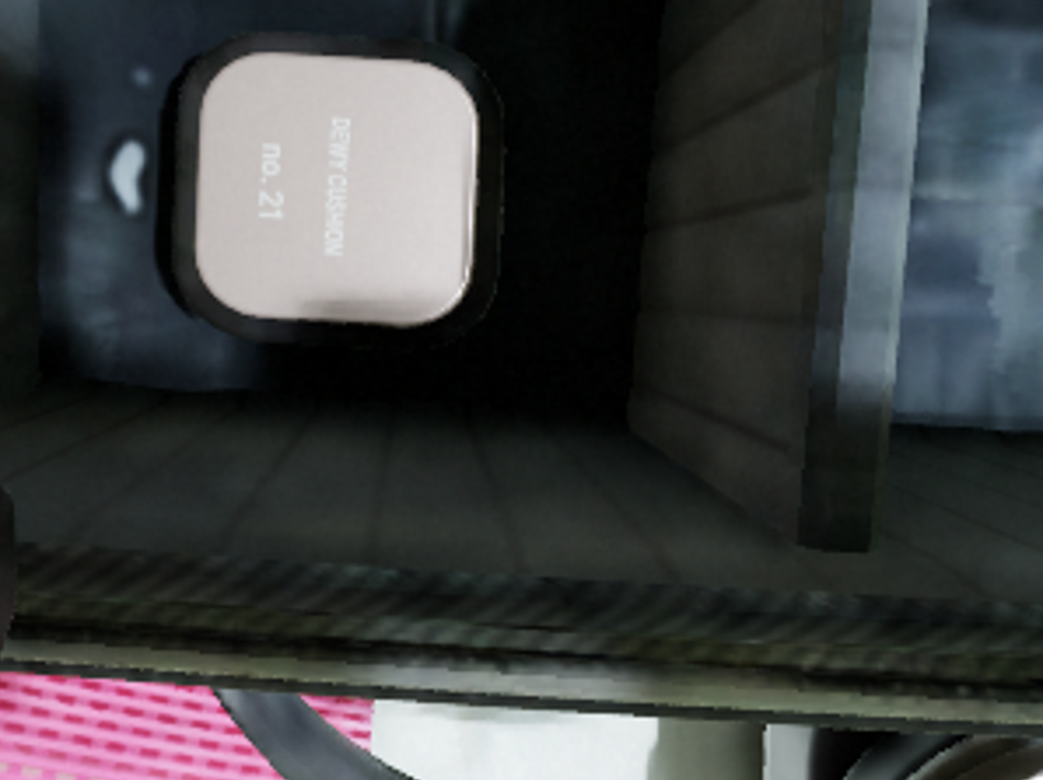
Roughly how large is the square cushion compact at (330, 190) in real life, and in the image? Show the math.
Real size ≈ 6.3 cm
Endpoints: (175, 183), (503, 199)
Size in the image = √((503 − 175)² + (199 − 183)²) = 328 px
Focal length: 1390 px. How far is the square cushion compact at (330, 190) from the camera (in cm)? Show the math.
Distance from the camera = focal length × real size / size in the image = 1390 × 6.3 / 328 = 26.7 cm
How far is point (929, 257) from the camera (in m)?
0.28
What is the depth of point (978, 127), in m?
0.28
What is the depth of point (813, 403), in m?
0.16
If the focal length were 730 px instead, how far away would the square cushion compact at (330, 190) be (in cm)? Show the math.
Distance from the camera = focal length × real size / size in the image = 730 × 6.3 / 328 = 14.0 cm
